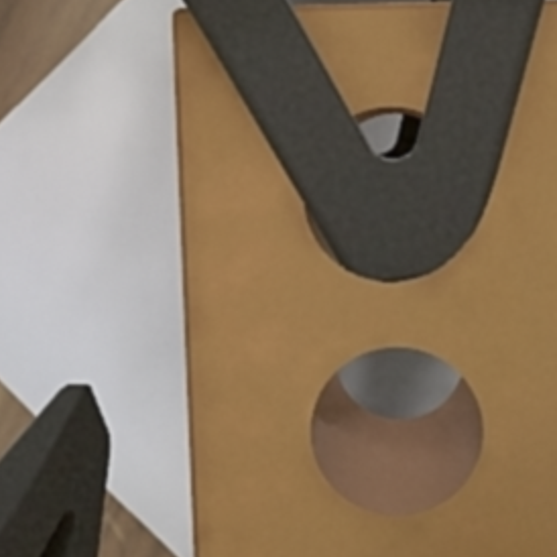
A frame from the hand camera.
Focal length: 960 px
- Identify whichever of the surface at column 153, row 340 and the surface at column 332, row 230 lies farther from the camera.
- The surface at column 153, row 340.
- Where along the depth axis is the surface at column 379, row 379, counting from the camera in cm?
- Around 24.0 cm.
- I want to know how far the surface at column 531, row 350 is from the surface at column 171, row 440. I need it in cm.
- Around 15.2 cm.
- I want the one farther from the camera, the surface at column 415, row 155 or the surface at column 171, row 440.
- The surface at column 171, row 440.
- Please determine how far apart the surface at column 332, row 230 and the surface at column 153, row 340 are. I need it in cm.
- Around 14.1 cm.
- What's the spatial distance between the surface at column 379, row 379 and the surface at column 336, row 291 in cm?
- Around 13.0 cm.
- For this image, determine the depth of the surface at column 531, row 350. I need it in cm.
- Around 11.1 cm.
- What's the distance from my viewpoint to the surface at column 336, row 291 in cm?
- Around 11.3 cm.
